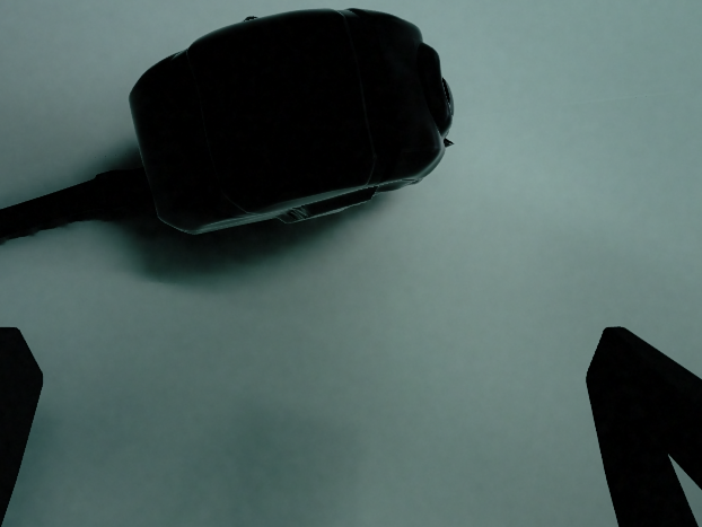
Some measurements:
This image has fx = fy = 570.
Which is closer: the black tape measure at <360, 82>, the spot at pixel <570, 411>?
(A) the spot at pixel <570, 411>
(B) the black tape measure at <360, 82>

B

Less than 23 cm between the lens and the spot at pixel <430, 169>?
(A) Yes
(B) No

A

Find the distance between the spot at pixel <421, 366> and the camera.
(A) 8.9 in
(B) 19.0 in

A

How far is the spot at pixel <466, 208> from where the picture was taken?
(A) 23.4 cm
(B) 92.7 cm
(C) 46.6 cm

A

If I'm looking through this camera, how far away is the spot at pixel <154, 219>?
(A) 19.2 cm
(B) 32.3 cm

A

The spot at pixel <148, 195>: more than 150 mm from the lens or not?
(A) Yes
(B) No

A

